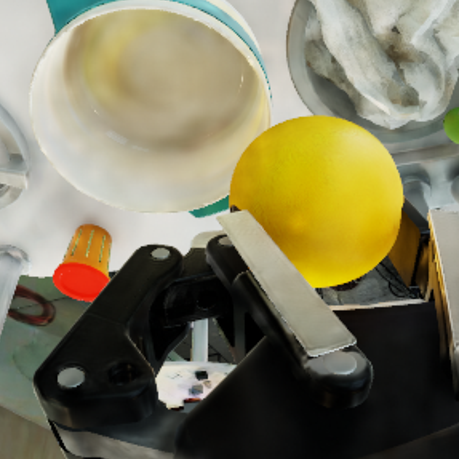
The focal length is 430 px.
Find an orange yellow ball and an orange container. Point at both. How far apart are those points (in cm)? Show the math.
Orange yellow ball: at (311, 173), depth ~ 12.9 cm
Orange container: at (91, 253), depth ~ 34.3 cm
Difference across the image ~ 16.4 cm
Depth difference = 34.3 - 12.9 = 21.4 cm
Total distance = sqrt(difference across the image**2 + depth difference**2) = sqrt(16.4**2 + 21.4**2) = 27.0 cm
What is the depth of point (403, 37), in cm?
24.0
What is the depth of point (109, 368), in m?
0.07
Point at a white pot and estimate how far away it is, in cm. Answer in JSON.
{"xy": [122, 136], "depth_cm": 27.3}
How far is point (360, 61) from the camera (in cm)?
25.2
